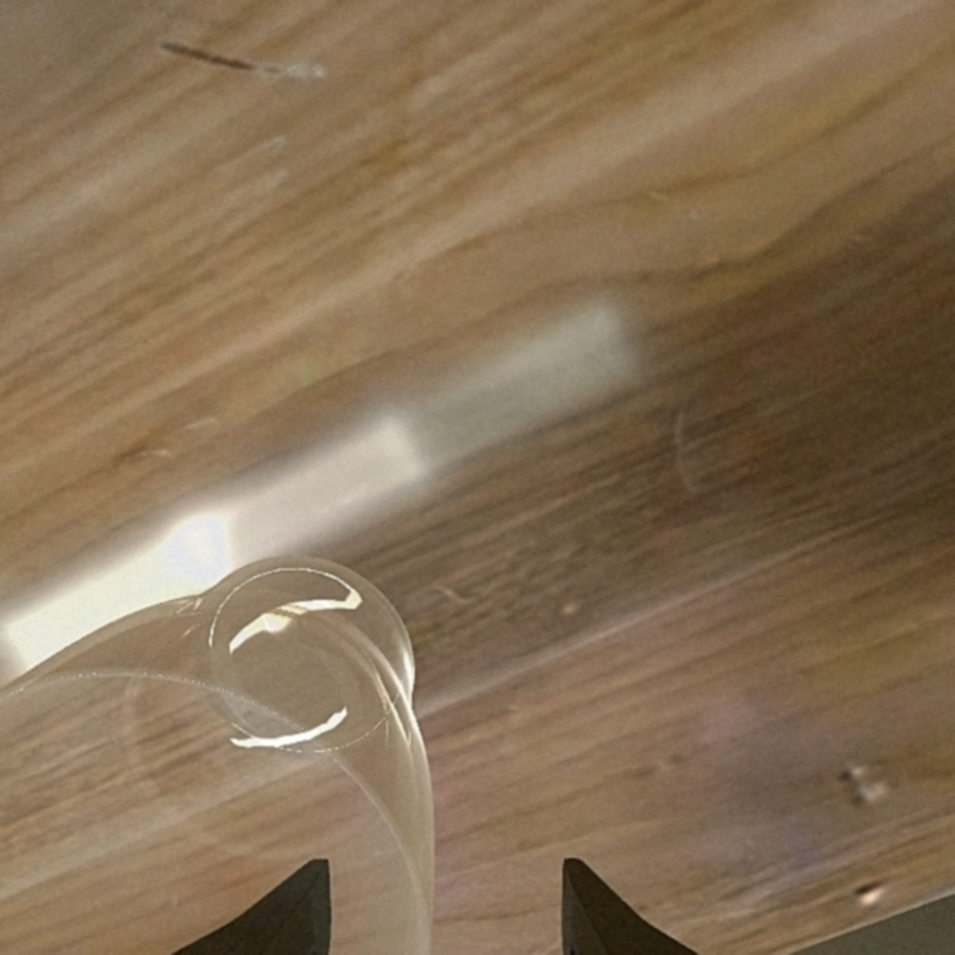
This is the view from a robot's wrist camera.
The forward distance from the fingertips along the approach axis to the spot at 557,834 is 0.097 m.
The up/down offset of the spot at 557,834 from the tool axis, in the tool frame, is 0.055 m down.
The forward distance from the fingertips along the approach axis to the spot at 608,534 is 0.098 m.
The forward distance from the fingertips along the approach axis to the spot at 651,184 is 0.098 m.
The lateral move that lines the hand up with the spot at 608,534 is 0.038 m right.
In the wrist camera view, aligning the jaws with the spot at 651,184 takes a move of 0.046 m right and 0.117 m up.
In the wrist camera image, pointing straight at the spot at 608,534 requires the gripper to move up.
